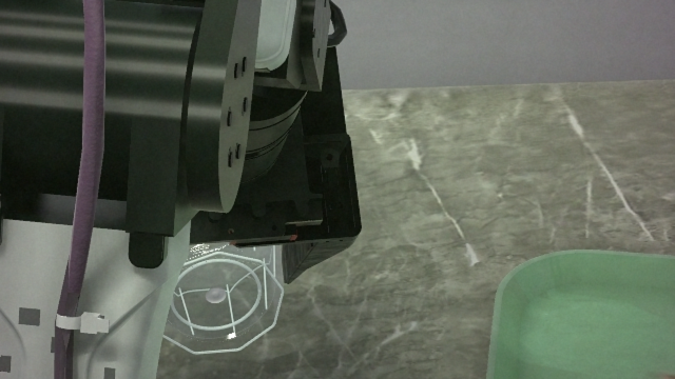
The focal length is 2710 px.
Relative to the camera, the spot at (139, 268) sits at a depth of 2.7 ft.
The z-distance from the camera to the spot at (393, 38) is 5.2 ft.
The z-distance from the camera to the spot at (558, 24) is 5.2 ft.
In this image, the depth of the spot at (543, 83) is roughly 5.2 ft.
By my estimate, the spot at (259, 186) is 4.0 ft from the camera.
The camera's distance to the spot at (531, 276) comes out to 4.6 ft.
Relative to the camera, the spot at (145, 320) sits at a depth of 2.7 ft.
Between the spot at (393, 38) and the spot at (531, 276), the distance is 0.7 ft.
